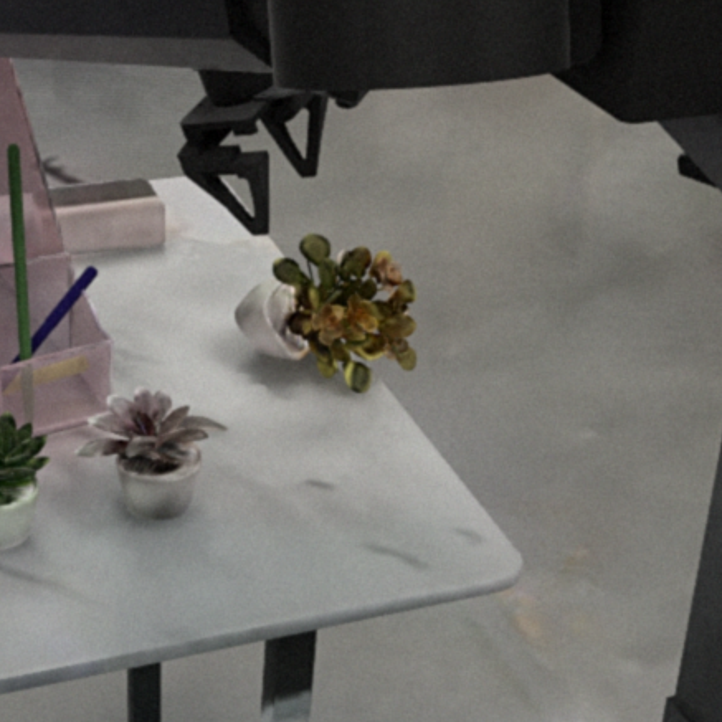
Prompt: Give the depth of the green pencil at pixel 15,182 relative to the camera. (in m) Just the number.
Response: 1.31

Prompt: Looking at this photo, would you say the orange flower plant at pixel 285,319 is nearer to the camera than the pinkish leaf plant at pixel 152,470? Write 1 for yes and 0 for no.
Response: 0

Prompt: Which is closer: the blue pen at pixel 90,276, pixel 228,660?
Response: blue pen at pixel 90,276

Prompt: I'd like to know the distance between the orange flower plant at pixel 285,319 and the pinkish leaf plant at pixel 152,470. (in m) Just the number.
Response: 0.24

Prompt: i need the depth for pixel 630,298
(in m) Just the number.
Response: 3.21

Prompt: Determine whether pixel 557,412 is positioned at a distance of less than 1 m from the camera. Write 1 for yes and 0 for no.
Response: 0

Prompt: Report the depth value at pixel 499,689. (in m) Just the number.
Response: 2.23

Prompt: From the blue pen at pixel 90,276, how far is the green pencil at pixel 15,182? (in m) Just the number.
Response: 0.09

